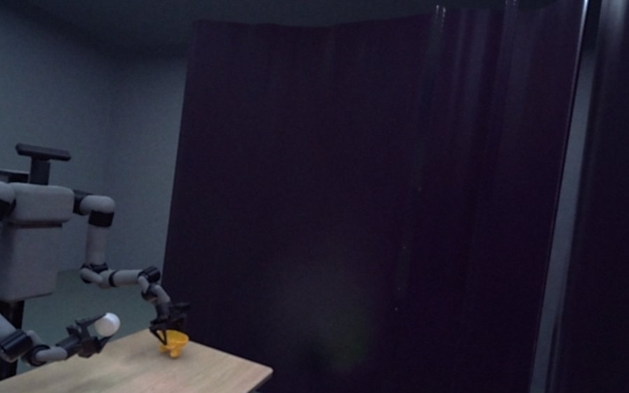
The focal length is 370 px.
Input: Estimate depth: the yellow soap dish @ (173,342). Give it in centimeters. No need to be exact. Don't use digits.
Output: One hundred thirty centimetres
Input: From this vantage point, how far off is the point at (194,356), in centimeters? No need to be exact. Don't use digits.
Output: One hundred thirty-six centimetres
Input: how far past the point at (3,186) is the point at (239,365), depth-wise
Give it in centimeters. No need to be exact. Don't use digits.
Output: Twenty centimetres
Input: Is the point at (12,356) nearer the camera than the point at (62,151), or is it the reverse?
Output: The point at (12,356)
